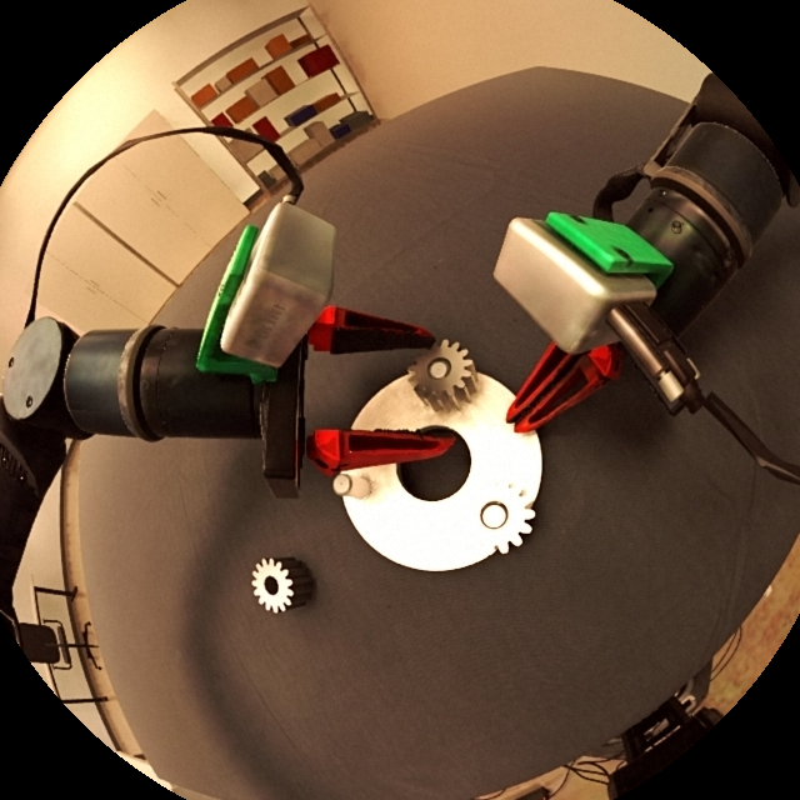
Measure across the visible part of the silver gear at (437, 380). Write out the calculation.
Actual size ≈ 4.0 cm
Edges: (413, 390), (473, 366)
Size in the image = √((473 - 413)² + (390 - 366)²) = 65 px
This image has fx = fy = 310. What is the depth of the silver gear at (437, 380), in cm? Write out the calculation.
Depth = focal length × actual size / size in the image = 310 × 4.0 / 65 = 19.1 cm
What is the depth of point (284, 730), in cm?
15.1
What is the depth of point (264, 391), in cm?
12.1
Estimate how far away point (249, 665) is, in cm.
18.8
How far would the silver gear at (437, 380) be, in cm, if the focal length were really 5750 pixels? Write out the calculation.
Depth = focal length × actual size / size in the image = 5750 × 4.0 / 65 = 353.8 cm
